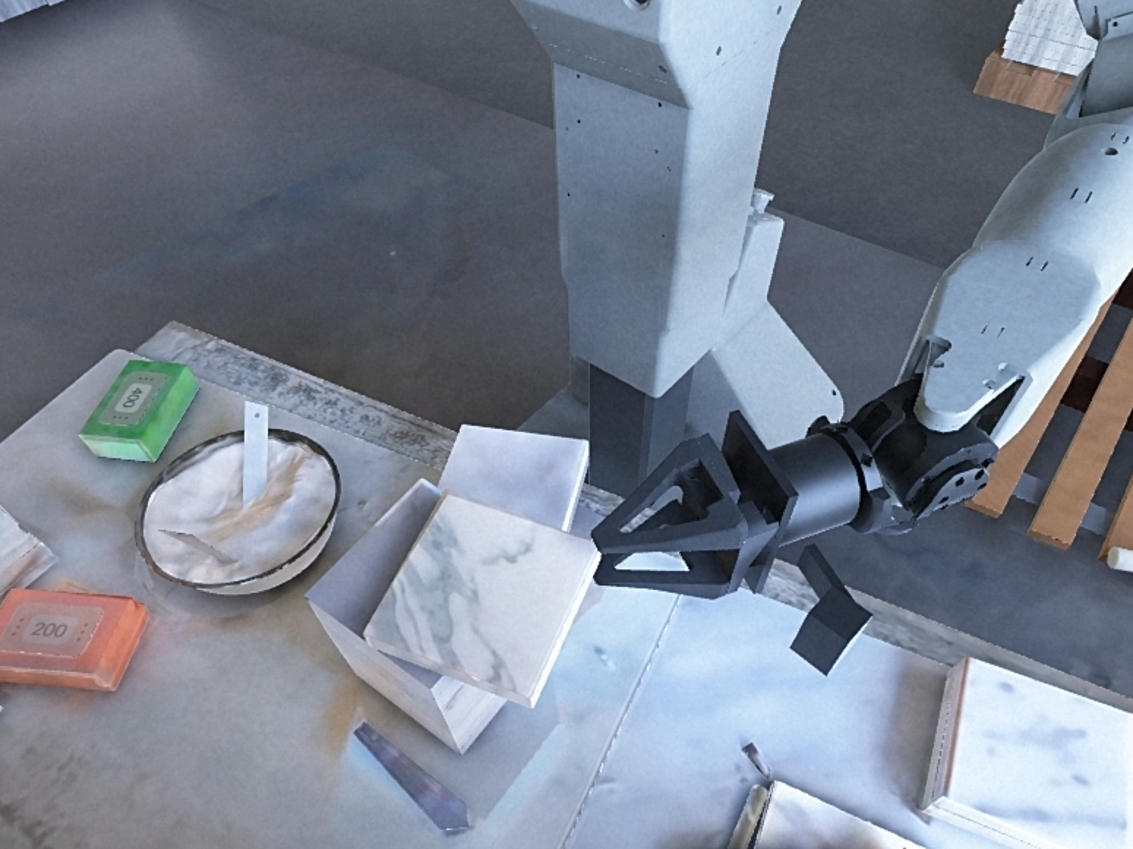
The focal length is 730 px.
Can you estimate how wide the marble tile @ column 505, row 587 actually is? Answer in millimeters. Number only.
103

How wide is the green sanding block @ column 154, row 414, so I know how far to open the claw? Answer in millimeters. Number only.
66

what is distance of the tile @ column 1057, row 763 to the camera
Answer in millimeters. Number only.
436

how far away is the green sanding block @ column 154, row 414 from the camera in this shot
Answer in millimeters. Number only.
630

